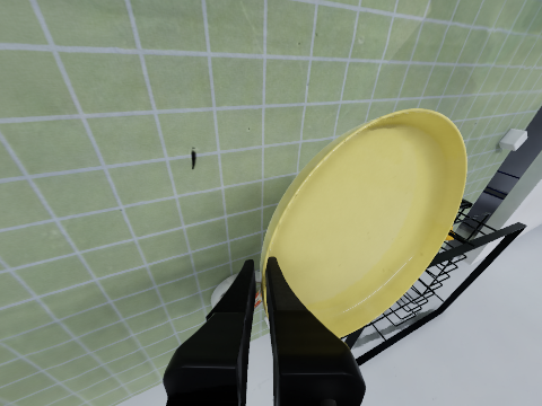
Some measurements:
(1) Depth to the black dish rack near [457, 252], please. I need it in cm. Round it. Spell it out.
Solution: Thirty-one centimetres.
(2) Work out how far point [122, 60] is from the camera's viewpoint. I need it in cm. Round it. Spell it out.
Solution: Fourteen centimetres.
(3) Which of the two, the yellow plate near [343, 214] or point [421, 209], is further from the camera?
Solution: Point [421, 209].
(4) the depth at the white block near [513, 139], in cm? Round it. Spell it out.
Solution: Forty-six centimetres.
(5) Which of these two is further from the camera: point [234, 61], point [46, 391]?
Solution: Point [46, 391].
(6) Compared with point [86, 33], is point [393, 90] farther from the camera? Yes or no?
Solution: Yes.
